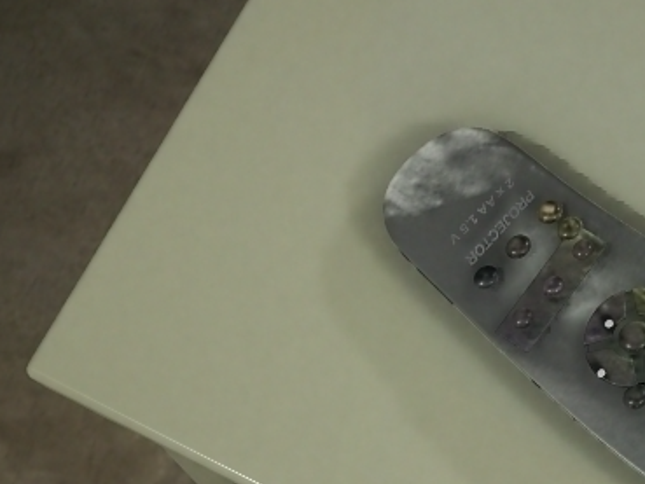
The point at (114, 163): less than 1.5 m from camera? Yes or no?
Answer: no
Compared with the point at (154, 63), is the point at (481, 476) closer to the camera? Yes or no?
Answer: yes
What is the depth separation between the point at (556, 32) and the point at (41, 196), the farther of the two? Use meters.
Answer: 1.30 m
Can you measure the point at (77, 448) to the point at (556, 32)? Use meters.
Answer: 1.26 m
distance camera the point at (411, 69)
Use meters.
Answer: 0.61 m
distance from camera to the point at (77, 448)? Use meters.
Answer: 1.80 m
